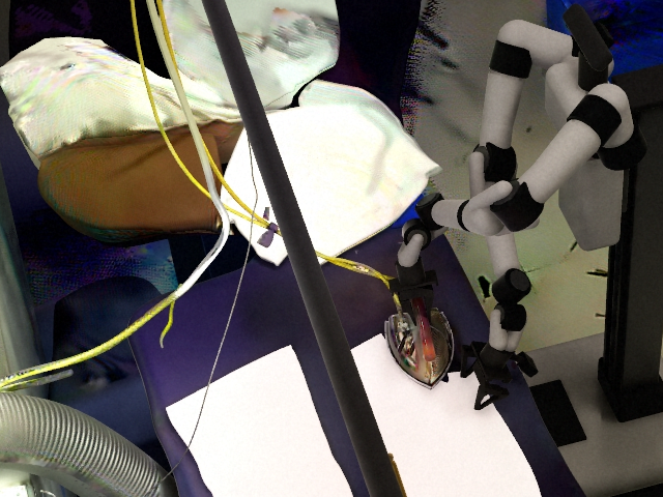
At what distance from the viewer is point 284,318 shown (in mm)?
3295

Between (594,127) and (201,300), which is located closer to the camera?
(594,127)

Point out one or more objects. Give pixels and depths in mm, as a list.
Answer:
- silver iron [409, 353]: 3125 mm

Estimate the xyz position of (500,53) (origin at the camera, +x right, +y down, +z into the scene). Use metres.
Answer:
(0.353, -0.407, 3.061)

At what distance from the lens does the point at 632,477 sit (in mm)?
3590

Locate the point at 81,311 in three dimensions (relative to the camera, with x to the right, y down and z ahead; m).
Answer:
(-0.683, 0.171, 4.030)

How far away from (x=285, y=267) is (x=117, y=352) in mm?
684

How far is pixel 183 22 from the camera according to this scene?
3.838 m

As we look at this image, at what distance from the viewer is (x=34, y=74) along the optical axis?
12.598ft

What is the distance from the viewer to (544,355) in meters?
3.862

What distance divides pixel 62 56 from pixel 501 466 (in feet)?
5.568

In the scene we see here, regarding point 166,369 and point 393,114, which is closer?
point 166,369

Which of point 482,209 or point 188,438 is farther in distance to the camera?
point 188,438

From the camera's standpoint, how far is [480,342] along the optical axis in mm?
3063

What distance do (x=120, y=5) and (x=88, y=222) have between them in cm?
98.3

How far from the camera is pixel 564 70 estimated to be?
300.2cm

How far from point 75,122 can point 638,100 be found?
1.408m

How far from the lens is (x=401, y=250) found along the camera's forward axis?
3.074 metres
